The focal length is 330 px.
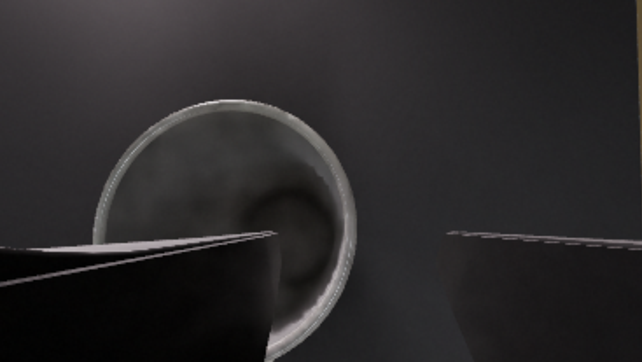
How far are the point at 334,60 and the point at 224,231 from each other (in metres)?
0.149

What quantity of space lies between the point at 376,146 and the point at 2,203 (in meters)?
0.280

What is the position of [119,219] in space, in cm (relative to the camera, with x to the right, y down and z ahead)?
(-6.8, 1.3, 11.2)

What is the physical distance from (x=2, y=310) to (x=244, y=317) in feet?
0.135

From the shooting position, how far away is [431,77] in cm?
23.9

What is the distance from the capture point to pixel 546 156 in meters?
0.222

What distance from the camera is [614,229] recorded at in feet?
0.685

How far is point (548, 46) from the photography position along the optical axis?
237 millimetres

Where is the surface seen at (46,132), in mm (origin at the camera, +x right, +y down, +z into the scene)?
(-211, -37, 255)

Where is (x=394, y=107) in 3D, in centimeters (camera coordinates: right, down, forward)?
(5.4, -5.2, 23.7)

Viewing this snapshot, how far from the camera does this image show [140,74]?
0.259 metres

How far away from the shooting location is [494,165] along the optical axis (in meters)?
0.223

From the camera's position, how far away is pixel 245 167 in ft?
0.549

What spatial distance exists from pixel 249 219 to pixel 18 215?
176 millimetres

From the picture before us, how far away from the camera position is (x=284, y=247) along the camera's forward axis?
21.7 cm

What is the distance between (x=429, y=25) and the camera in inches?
9.76

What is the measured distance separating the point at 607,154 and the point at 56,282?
11.43 inches

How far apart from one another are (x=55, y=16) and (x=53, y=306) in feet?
1.179
